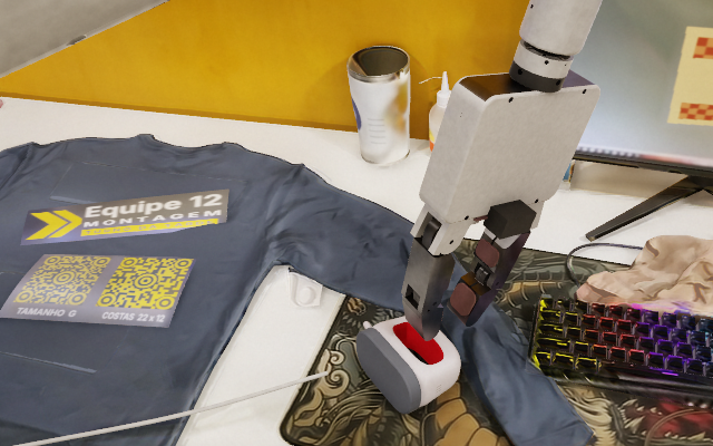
the beige rag @ [676, 273] camera distance = 0.825 m
viewer distance to the clear plastic packaging @ [300, 285] = 0.916 m
estimated depth of the point at [662, 330] = 0.770 m
d_depth(the point at [712, 131], the point at [514, 432]) = 0.130 m
the beige rag @ [676, 273] → the point at [226, 154] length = 0.692 m
depth reading for the point at [694, 248] = 0.844 m
